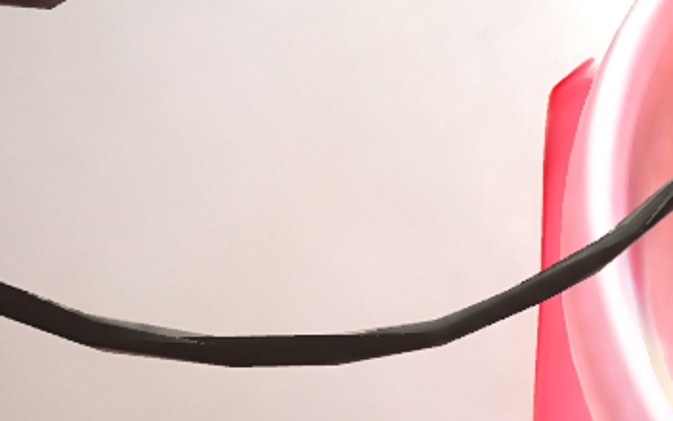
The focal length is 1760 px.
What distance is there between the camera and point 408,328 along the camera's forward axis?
1.098 ft

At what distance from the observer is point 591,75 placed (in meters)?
0.738

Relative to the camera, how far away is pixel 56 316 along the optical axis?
29.6 cm

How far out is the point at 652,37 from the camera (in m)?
0.495

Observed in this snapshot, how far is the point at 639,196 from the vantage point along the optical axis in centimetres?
46.9

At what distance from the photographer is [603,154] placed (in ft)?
1.557

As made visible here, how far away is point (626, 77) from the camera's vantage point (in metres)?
0.489

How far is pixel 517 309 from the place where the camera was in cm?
34.8

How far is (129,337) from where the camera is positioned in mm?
303
